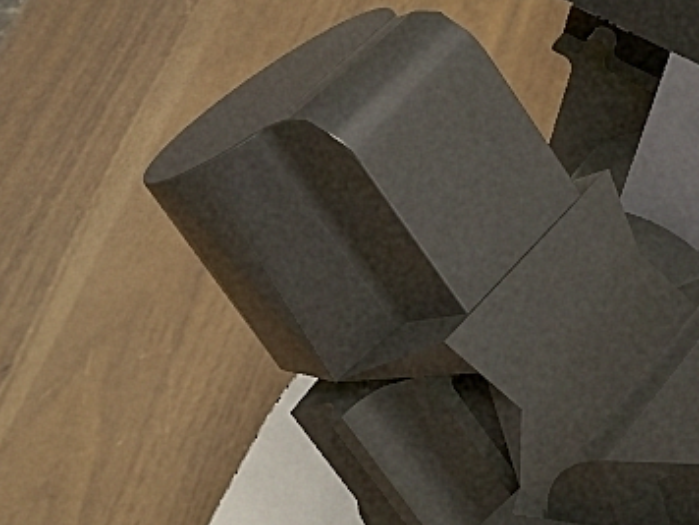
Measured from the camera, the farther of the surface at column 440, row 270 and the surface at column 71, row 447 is the surface at column 71, row 447.
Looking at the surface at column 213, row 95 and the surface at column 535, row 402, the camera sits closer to the surface at column 535, row 402.
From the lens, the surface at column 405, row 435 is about thirty-three centimetres away.
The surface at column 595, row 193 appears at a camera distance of thirty-two centimetres.
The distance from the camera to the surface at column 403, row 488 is thirty-three centimetres.
